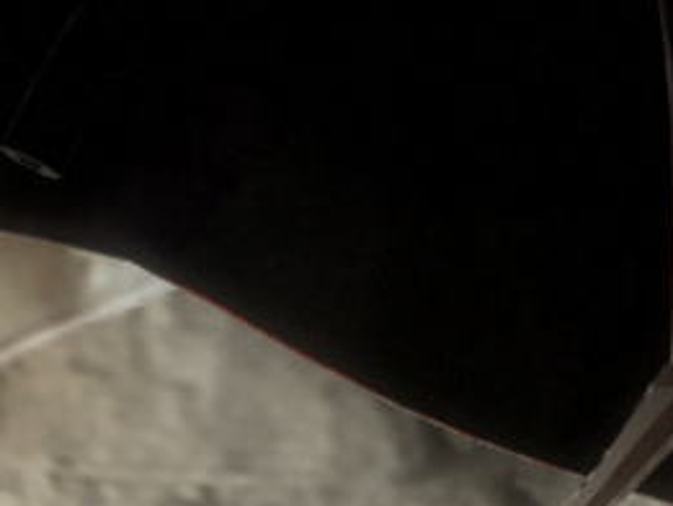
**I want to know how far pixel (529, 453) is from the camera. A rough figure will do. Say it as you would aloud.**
Seven centimetres

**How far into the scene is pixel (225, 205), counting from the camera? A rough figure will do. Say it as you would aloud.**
Seven centimetres

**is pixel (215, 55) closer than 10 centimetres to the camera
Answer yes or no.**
Yes

